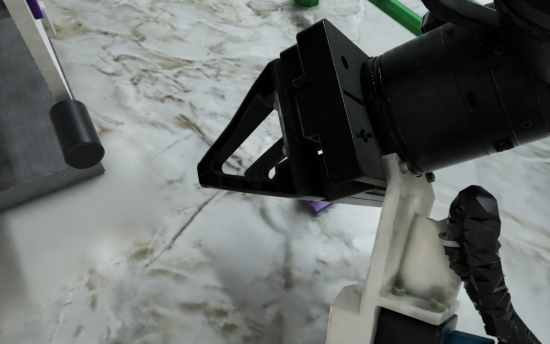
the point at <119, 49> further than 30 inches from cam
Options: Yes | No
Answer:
No
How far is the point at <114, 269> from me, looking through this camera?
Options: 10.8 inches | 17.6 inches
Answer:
10.8 inches
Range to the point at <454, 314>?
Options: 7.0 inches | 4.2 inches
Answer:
7.0 inches
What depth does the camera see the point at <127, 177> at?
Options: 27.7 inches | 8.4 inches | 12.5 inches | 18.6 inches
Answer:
12.5 inches
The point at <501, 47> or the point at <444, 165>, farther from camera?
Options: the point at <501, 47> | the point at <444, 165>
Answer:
the point at <444, 165>
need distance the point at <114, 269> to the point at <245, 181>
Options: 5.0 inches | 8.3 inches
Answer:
5.0 inches
